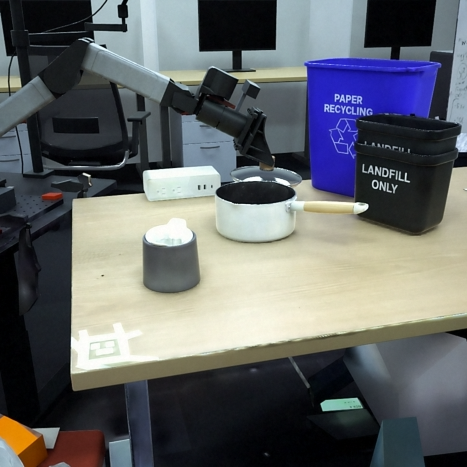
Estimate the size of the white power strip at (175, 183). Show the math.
Physical size ≈ 18.4 cm
Edges: (143, 186), (220, 179)
Size in pixels = √((220 - 143)² + (186 - 179)²) = 77 px
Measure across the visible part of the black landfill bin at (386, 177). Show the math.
Physical size ≈ 18.4 cm
Edges: (354, 184), (448, 191)
Size in pixels = √((448 - 354)² + (191 - 184)²) = 94 px
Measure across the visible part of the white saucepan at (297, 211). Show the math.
Physical size ≈ 28.6 cm
Edges: (215, 211), (363, 211)
Size in pixels = 363 - 215 = 148 px
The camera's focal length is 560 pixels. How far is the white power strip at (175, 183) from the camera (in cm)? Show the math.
Depth = focal length × physical size / size in pixels = 560 × 18.4 / 77 = 133.8 cm
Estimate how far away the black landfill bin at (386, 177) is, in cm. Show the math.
Depth = focal length × physical size / size in pixels = 560 × 18.4 / 94 = 109.6 cm
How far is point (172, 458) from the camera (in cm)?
157.2
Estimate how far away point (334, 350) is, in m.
2.067
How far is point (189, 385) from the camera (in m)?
1.880
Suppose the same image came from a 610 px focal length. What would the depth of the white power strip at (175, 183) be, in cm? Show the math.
Depth = focal length × physical size / size in pixels = 610 × 18.4 / 77 = 145.8 cm
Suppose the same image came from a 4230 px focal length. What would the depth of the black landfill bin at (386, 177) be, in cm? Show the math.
Depth = focal length × physical size / size in pixels = 4230 × 18.4 / 94 = 828.0 cm
